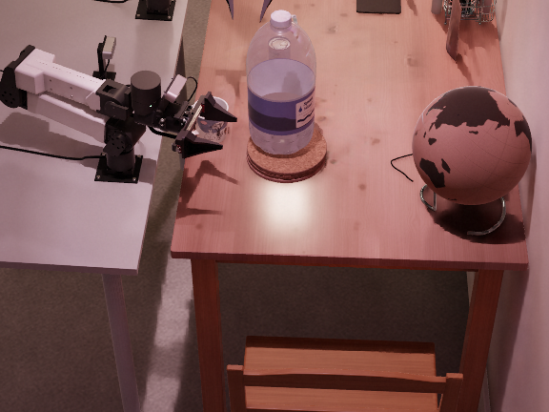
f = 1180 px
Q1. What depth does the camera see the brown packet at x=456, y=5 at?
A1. 2.87 metres

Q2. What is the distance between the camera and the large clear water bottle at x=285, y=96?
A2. 2.49 metres

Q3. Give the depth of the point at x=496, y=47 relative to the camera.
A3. 2.96 metres

